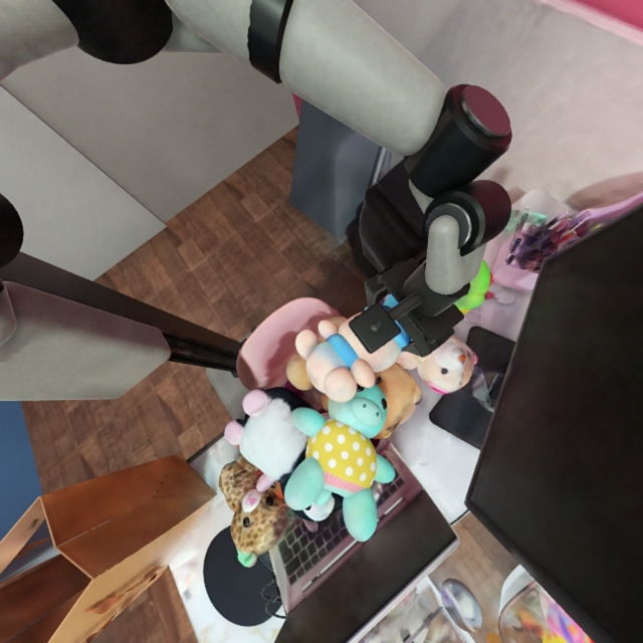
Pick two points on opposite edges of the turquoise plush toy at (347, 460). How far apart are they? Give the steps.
Physical size ≈ 12.9 cm
Edges: (305, 457), (391, 464)
Apparent size = sqrt((391 - 305)^2 + (464 - 457)^2) = 86 px
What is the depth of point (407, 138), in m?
0.196
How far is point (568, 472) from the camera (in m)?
0.258
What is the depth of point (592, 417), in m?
0.258
